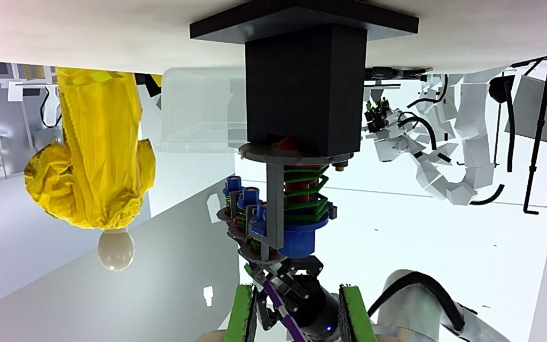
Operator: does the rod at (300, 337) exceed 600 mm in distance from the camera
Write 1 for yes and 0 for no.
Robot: 0
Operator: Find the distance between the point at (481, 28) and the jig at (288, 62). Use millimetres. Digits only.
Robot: 124
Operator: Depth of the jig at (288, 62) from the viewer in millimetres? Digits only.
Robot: 159
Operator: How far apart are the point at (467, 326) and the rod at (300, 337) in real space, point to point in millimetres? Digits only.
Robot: 378
